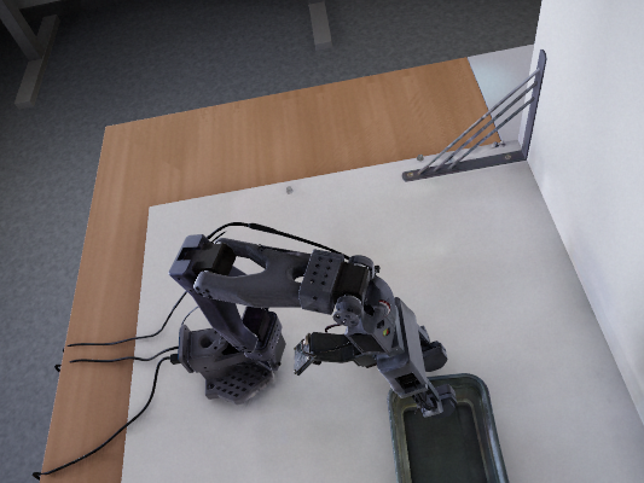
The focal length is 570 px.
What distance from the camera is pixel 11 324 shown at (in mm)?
1781

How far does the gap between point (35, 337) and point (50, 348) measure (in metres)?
0.072

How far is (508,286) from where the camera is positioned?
75.2 cm

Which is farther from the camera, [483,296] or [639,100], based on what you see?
[483,296]

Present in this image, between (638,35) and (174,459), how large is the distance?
66.2 cm

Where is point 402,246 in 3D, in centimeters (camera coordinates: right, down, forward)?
(11.5, 0.8, 81.3)

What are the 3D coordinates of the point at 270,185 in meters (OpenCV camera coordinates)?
(-0.084, -0.091, 0.921)

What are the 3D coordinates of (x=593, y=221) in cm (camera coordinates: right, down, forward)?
(31.6, -2.3, 66.6)

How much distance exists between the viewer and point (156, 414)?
722 mm

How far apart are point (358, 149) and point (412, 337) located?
468 mm

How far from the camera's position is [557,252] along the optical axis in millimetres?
769

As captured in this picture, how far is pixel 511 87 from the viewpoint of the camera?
39.02 inches

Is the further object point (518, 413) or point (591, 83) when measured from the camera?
point (518, 413)

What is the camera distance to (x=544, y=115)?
2.508 feet

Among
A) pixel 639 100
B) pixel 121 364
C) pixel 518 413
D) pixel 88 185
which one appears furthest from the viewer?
pixel 88 185

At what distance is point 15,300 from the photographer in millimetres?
1835

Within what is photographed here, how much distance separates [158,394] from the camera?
738 millimetres

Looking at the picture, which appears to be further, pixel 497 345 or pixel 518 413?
pixel 497 345

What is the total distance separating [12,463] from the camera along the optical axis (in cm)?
151.5

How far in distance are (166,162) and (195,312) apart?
0.338 meters

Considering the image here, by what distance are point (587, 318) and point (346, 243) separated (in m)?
0.332

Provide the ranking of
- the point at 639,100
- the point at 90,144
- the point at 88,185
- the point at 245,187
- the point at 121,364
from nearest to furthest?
the point at 639,100, the point at 121,364, the point at 245,187, the point at 88,185, the point at 90,144

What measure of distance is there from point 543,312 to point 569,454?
175 mm
